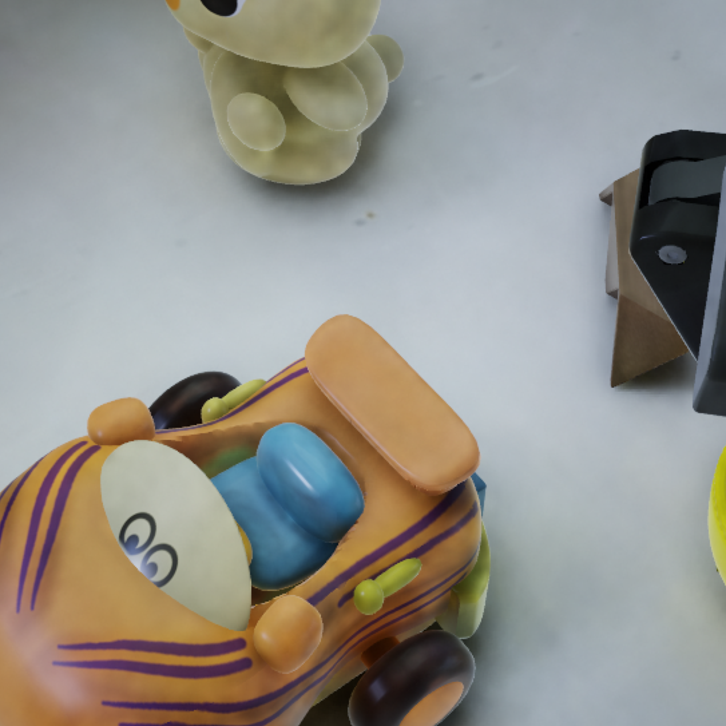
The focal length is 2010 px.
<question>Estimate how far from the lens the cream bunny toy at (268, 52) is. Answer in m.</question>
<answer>In camera coordinates, the cream bunny toy at (268, 52) has a depth of 0.490m.</answer>
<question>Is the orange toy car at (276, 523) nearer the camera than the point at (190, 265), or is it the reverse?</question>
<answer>The nearer to the camera, of the orange toy car at (276, 523) and the point at (190, 265), is the orange toy car at (276, 523).</answer>
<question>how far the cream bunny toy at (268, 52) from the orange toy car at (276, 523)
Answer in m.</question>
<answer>The distance separating the cream bunny toy at (268, 52) and the orange toy car at (276, 523) is roughly 0.122m.</answer>
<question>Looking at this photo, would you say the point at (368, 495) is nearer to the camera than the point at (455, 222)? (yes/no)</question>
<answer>Yes</answer>
